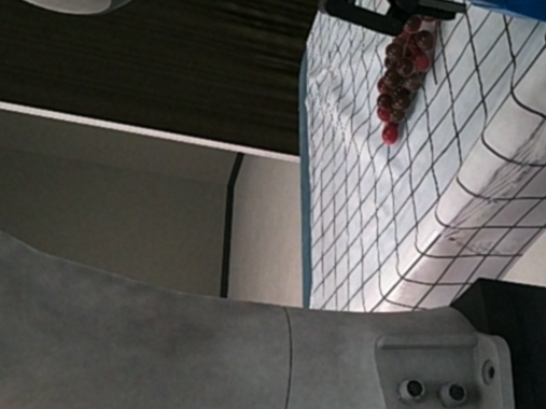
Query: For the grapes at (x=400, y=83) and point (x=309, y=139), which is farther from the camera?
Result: The farther one is point (x=309, y=139).
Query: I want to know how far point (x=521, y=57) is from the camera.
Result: About 0.486 meters from the camera.
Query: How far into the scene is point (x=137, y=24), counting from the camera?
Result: Somewhere near 1.531 meters.
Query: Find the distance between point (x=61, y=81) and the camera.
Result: It's about 1.592 meters away.
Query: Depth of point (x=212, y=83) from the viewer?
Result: About 1.628 meters from the camera.
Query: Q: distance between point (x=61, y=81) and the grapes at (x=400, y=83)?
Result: Just about 1.123 meters.
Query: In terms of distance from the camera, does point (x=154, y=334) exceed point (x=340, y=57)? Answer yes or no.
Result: no
